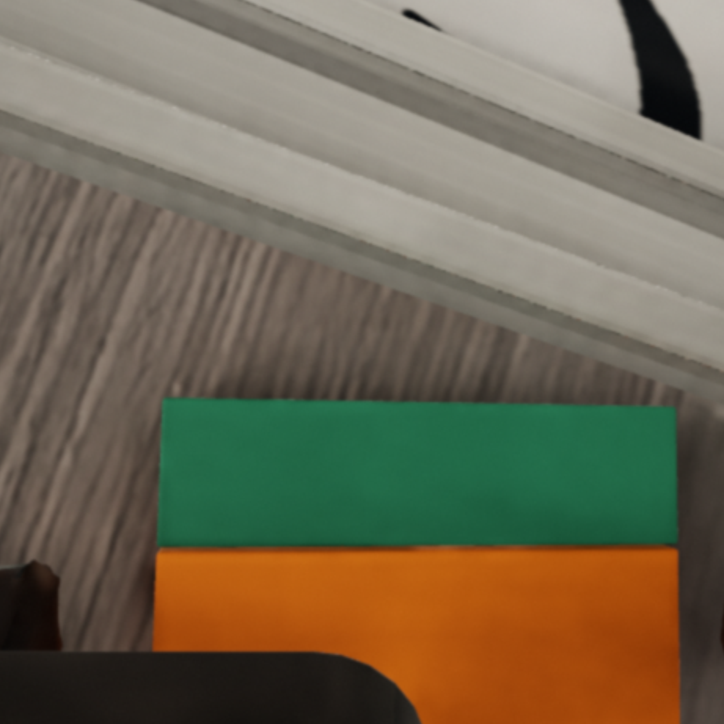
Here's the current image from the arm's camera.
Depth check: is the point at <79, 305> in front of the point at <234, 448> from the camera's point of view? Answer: no
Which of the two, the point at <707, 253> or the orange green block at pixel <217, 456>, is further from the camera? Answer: point at <707, 253>
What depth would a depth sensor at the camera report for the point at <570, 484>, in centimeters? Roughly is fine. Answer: 12
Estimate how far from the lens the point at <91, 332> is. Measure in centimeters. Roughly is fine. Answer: 15
